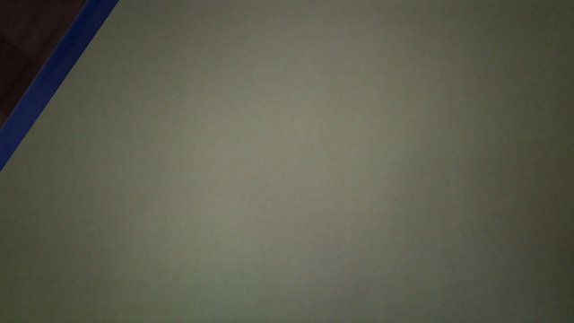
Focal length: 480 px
How far off is pixel (285, 112) from whoever took this picture in centimetres?
Answer:
11.0 cm from the camera.
How much is the distance from pixel (285, 112) to pixel (441, 67) in centimetres?
Answer:
roughly 3.6 cm
Tell me the distance from the viewpoint to pixel (166, 119). In centimetres, please.
Answer:
Looks like 11.1 cm.
What is the distance between pixel (217, 125) and pixel (166, 119), measured point to point in centimetres?
Answer:
1.2 cm
From this vantage point, how far off is pixel (229, 273) in centimetres?
Answer:
About 11.9 cm from the camera.
